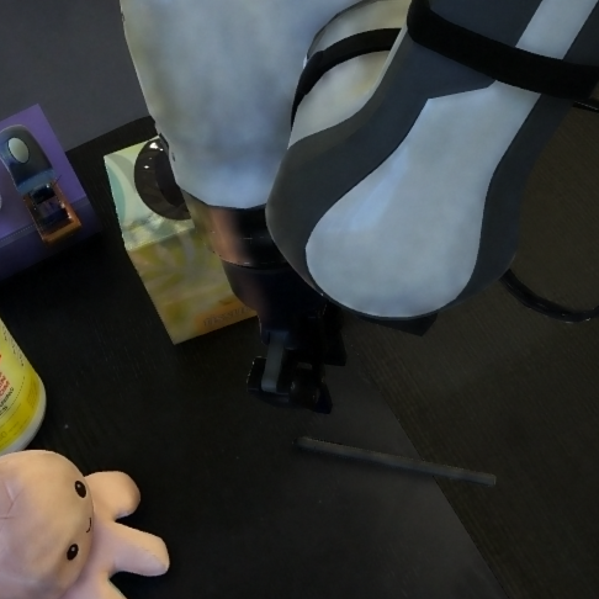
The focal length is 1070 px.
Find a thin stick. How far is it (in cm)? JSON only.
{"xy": [436, 471], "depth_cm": 77.0}
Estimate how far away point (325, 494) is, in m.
0.787
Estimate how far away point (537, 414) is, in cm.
159.9
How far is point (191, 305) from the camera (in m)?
0.867
